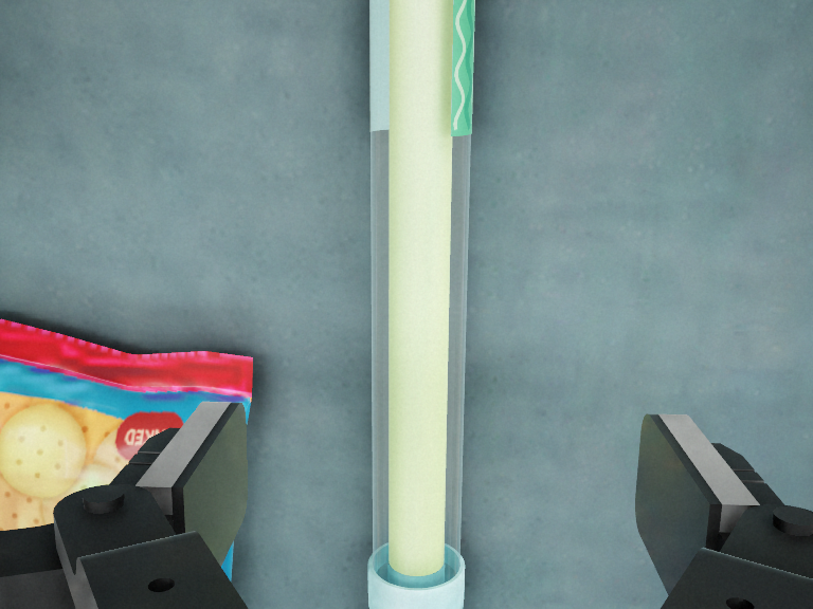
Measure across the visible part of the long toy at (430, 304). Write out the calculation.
True size ~ 2.8 cm
Opposite edges: (371, 304), (466, 304)
Apparent size = 466 - 371 = 95 px
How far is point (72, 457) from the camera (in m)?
0.26
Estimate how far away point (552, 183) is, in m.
0.27
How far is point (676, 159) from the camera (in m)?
0.27
